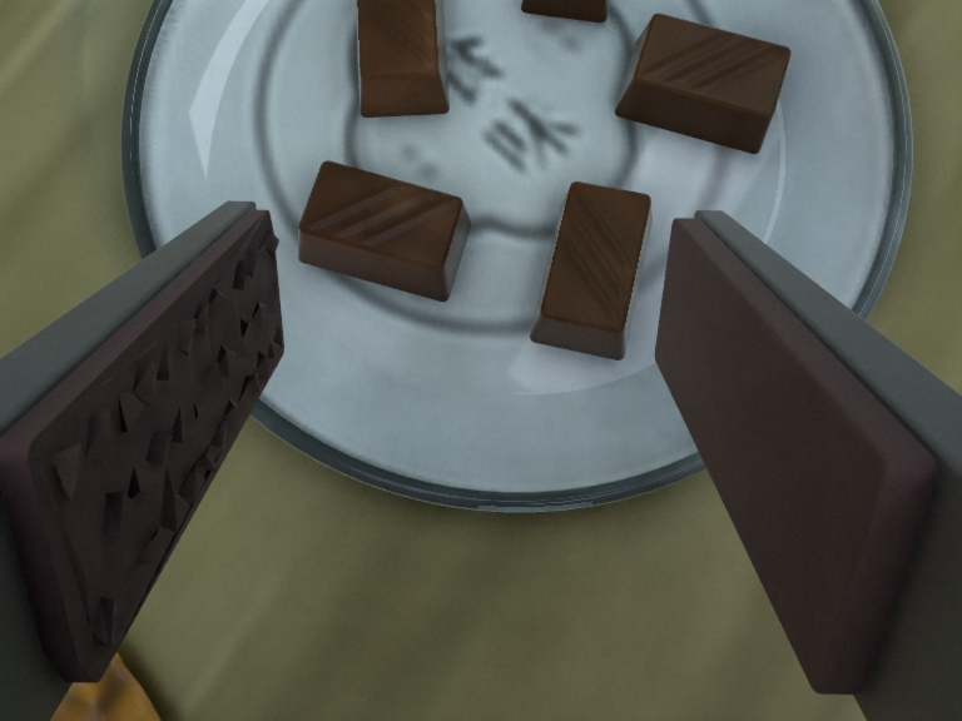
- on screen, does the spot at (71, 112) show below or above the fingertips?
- Above
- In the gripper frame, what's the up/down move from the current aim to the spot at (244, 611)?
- Down by 0.091 metres
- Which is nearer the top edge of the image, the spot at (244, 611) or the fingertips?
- The fingertips
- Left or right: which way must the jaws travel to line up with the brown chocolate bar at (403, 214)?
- Left
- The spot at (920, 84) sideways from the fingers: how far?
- Right by 0.114 metres
